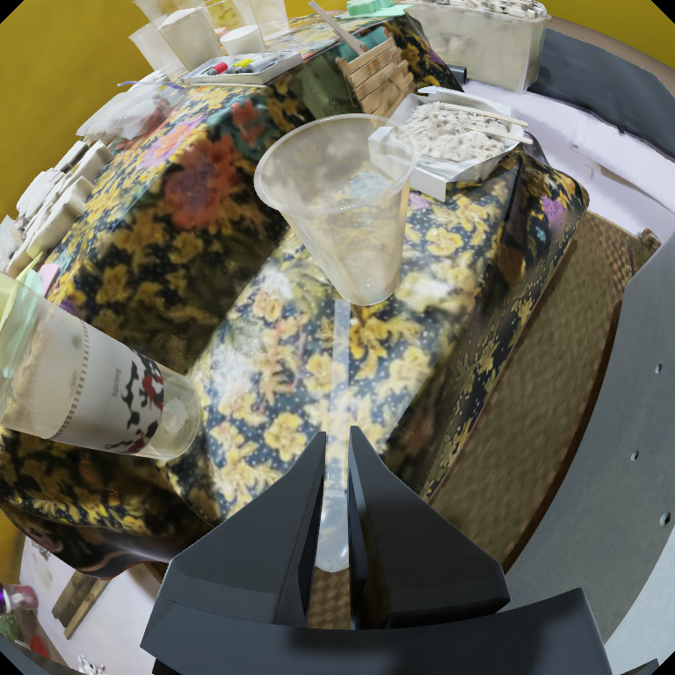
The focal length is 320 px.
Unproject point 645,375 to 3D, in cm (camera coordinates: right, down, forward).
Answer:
(27.8, 3.4, 18.8)

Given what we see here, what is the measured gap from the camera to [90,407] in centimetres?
12.7

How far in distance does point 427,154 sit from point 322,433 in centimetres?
28.6

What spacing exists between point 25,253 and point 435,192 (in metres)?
0.380

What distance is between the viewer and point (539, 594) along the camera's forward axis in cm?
15.8

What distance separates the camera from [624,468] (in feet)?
0.529

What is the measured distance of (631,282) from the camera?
0.284 meters

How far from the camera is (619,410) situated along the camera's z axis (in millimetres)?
212

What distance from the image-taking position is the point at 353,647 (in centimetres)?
2.8

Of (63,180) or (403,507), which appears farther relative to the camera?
(63,180)

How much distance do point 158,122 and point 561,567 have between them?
0.514 m

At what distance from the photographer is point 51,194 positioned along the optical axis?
0.204 metres

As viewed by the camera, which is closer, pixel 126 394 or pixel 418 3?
pixel 126 394

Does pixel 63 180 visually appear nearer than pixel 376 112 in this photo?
Yes

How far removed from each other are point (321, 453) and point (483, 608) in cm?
6.2

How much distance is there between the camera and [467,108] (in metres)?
0.271

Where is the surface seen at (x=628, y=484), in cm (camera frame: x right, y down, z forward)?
(21.4, 10.8, 14.4)

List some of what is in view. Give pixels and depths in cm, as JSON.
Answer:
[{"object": "printed plastic container", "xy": [54, 381], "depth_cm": 10.6}, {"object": "clear plastic bag", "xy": [129, 123], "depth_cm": 19.0}, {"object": "clear plastic cup", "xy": [340, 174], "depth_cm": 18.5}, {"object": "slatted wooden rack", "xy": [356, 95], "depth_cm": 25.5}]
